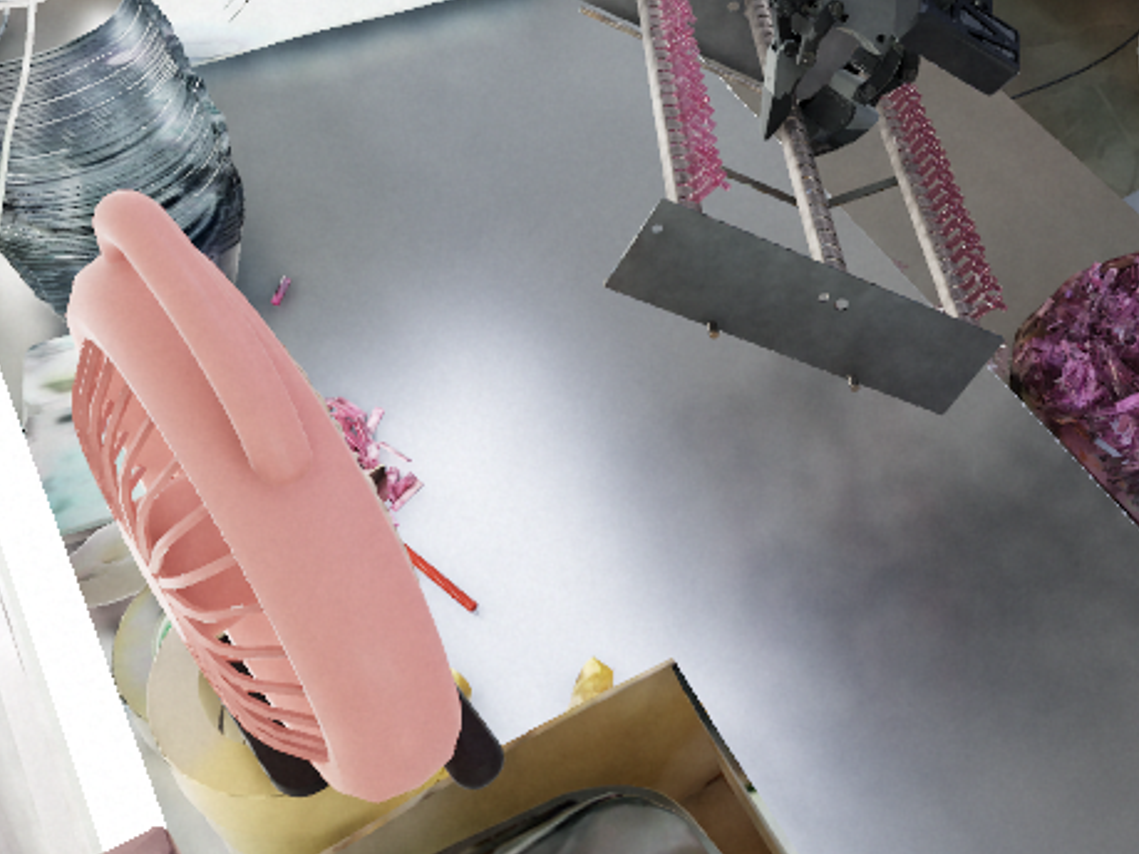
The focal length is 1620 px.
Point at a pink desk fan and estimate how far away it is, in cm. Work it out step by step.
Pixel: (296, 559)
Edges: (91, 223), (402, 793)
Apparent span = √((402 - 91)² + (793 - 223)²) = 649 px
True span ≈ 23.7 cm
Depth = focal length × true span / apparent span = 1620 × 23.7 / 649 = 59.2 cm
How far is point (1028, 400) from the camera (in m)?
1.121
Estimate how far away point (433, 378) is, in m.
1.114
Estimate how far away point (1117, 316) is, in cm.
117.2
